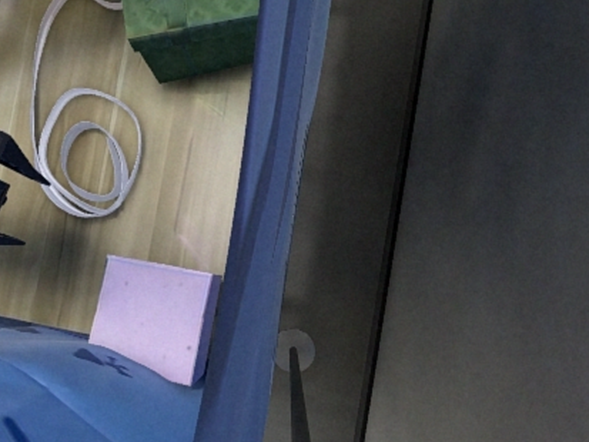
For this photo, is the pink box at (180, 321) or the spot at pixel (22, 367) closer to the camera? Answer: Measured from the camera, the closer of the pink box at (180, 321) and the spot at pixel (22, 367) is the spot at pixel (22, 367).
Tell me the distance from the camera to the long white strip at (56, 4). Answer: The distance from the camera to the long white strip at (56, 4) is 56.2 centimetres.
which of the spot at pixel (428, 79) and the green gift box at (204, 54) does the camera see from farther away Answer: As for the spot at pixel (428, 79) and the green gift box at (204, 54), the farther away is the spot at pixel (428, 79).
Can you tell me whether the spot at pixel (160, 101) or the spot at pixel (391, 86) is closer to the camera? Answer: Of the spot at pixel (160, 101) and the spot at pixel (391, 86), the lower depth value goes to the spot at pixel (160, 101).
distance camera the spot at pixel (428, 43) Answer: The spot at pixel (428, 43) sits 126.2 centimetres from the camera.
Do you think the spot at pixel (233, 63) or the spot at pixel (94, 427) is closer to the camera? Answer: Comparing the spot at pixel (233, 63) with the spot at pixel (94, 427), the nearer to the camera is the spot at pixel (94, 427).
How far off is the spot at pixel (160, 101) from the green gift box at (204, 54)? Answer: A straight line from the green gift box at (204, 54) to the spot at pixel (160, 101) would be 8.7 centimetres long.
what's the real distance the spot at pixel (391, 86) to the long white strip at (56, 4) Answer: The long white strip at (56, 4) lies at a distance from the spot at pixel (391, 86) of about 98.5 centimetres.
